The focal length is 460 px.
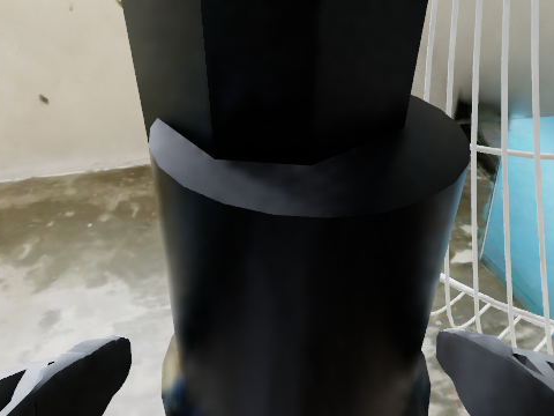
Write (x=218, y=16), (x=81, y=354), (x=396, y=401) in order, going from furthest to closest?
(x=81, y=354), (x=396, y=401), (x=218, y=16)

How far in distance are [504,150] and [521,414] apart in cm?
5.8

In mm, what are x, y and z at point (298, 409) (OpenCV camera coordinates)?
(3, 27, 63)

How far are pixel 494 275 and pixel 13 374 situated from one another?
1.17 metres

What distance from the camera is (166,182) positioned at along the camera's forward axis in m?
0.05

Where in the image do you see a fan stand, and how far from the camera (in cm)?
(292,191), 4.9 cm

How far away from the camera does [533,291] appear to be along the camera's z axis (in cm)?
102.2

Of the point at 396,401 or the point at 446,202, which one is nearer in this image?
the point at 446,202

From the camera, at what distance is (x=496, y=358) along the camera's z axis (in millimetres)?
91

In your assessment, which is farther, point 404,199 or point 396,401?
point 396,401

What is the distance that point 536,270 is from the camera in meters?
1.07

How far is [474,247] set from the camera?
0.13m

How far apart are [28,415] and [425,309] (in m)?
0.07

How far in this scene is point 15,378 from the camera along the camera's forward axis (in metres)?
0.09

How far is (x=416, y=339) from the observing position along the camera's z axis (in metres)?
0.07

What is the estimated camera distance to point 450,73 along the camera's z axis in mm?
110

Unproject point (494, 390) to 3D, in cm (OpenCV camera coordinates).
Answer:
(4.4, 3.7, 9.2)

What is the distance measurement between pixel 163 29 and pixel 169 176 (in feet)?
0.06
